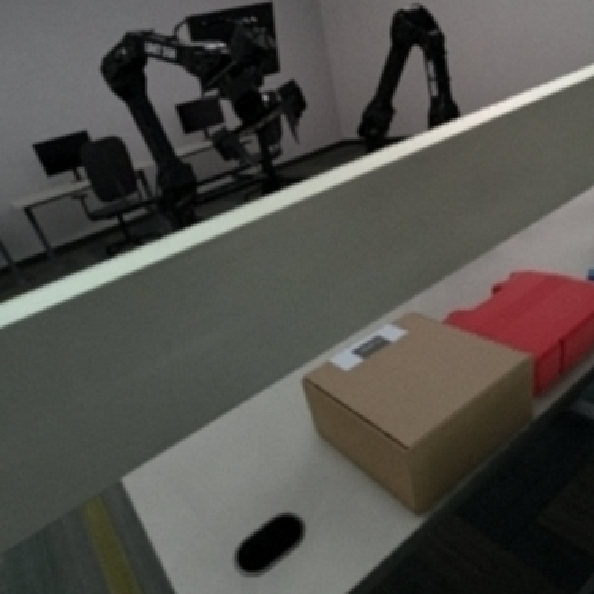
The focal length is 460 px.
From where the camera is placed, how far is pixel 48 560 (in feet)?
5.105

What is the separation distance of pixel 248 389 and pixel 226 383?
20 mm

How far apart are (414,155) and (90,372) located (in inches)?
11.20

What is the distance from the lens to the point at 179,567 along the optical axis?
1.831ft

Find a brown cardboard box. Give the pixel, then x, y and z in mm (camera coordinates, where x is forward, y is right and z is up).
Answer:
(367, 398), at (592, 93, -136)

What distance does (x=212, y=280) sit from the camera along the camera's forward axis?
0.299 m

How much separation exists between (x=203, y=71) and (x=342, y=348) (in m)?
0.586

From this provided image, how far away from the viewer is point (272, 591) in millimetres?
500

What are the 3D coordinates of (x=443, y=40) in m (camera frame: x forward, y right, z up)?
(1.140, 0.347, 0.599)

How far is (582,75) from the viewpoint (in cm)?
51.5

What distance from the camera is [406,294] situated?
0.407 metres

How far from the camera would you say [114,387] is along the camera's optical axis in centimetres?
27.8

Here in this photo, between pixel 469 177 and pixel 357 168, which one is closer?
pixel 357 168

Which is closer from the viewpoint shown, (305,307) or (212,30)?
(305,307)

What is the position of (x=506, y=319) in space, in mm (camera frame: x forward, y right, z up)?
(753, 348, -41)

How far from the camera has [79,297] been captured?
0.257 m

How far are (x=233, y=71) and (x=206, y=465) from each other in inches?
27.85

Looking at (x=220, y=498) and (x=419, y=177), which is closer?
(x=419, y=177)
